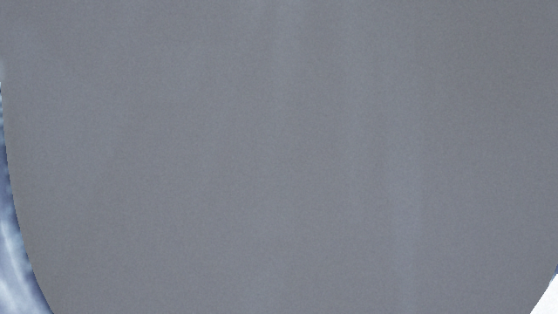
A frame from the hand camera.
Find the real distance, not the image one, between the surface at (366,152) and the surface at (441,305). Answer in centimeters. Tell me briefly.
The distance of the surface at (366,152) from the surface at (441,305) is about 2.1 centimetres.
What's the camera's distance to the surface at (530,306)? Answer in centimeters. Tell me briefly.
From where the picture was taken, the surface at (530,306) is about 6.2 centimetres away.
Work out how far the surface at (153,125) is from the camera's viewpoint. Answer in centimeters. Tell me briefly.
The camera sees the surface at (153,125) at a depth of 6.5 centimetres.
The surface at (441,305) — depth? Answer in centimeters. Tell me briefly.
In camera coordinates, the surface at (441,305) has a depth of 6.2 centimetres.
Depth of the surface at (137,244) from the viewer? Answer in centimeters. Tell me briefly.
The camera sees the surface at (137,244) at a depth of 6.3 centimetres.
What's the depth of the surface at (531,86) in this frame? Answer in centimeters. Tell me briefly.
Relative to the camera, the surface at (531,86) sits at a depth of 6.5 centimetres.
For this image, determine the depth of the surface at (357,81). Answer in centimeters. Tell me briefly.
In this image, the depth of the surface at (357,81) is roughly 6.5 centimetres.
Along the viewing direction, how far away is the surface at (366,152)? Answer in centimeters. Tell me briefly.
From the lens, the surface at (366,152) is about 6.4 centimetres away.
